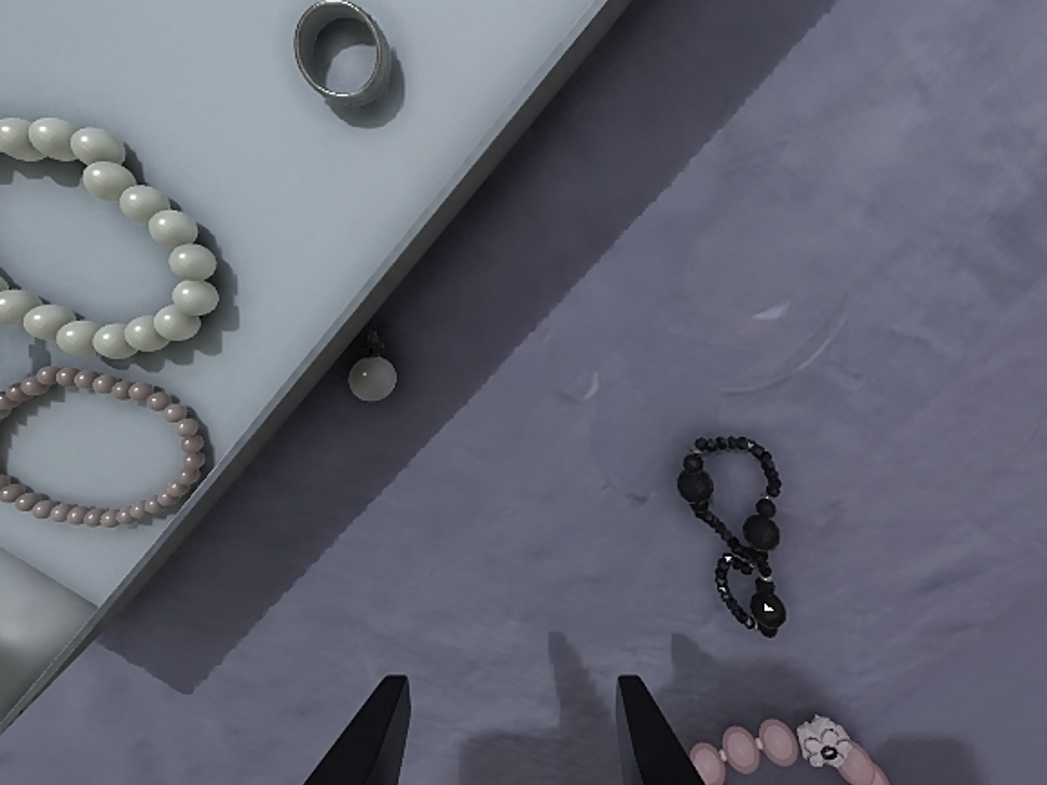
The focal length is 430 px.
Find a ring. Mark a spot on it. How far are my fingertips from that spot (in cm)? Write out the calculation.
Where the fingertips would meet: pixel (513, 693), depth: about 8.2 cm
Ring: pixel (325, 13), depth: about 10.5 cm
Ahead = object depth - fingertip depth = 10.5 - 8.2 = 2.3 cm
Right of the fingertips: about -4.7 cm
Down from the fingertips: about -14.6 cm
Distance = sqrt(ahead^2 + right^2 + down^2) = sqrt(2.3^2 + (-4.7)^2 + (-14.6)^2) = 15.5 cm
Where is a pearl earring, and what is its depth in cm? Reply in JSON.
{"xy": [366, 372], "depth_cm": 12.1}
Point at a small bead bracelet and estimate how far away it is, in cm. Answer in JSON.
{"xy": [17, 494], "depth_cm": 13.7}
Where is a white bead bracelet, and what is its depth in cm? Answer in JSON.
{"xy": [140, 203], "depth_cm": 11.1}
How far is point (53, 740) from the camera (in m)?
0.171
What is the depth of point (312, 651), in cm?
15.9
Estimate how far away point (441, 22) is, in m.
0.109
